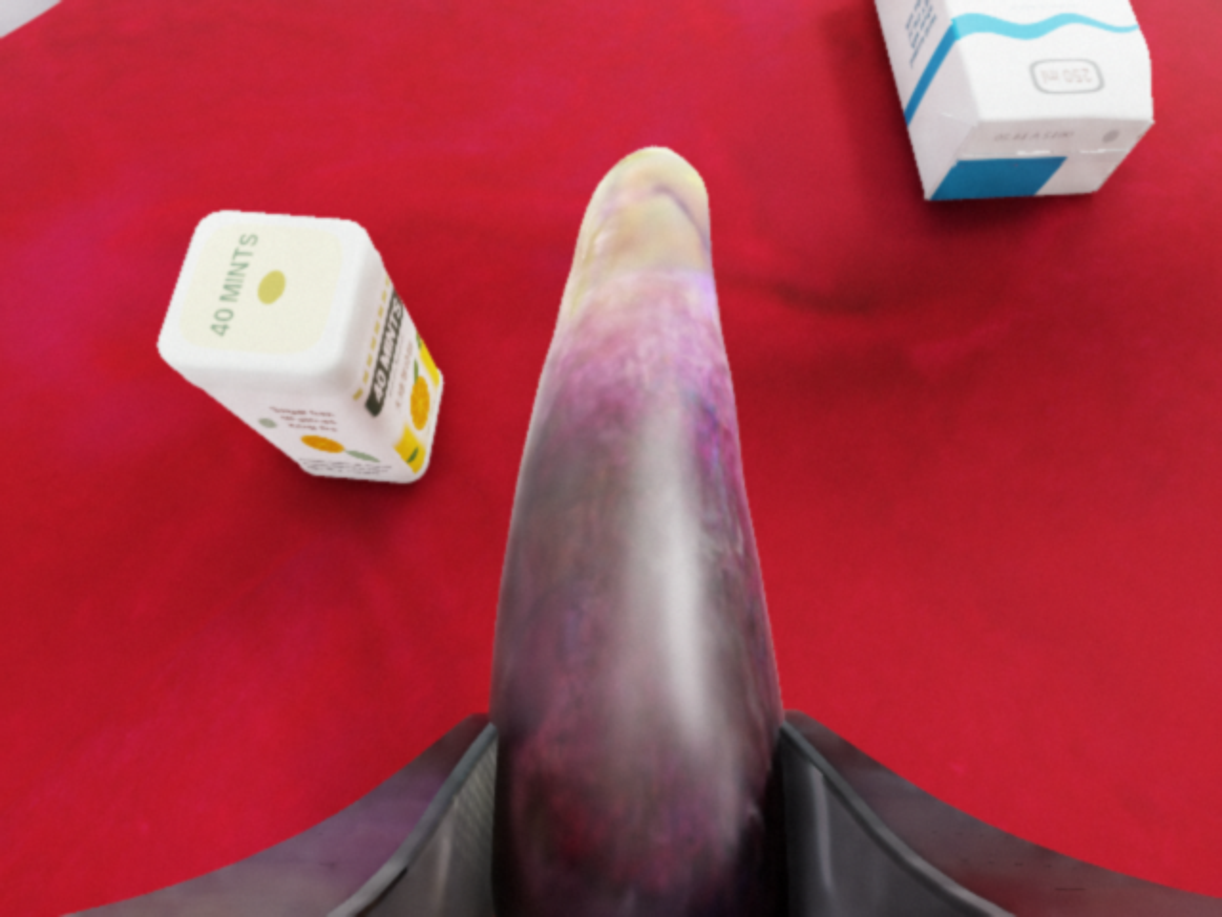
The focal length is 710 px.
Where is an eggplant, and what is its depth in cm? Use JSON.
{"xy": [653, 707], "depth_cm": 9.0}
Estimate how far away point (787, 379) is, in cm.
24.4
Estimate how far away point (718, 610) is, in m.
0.097
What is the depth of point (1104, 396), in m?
0.241
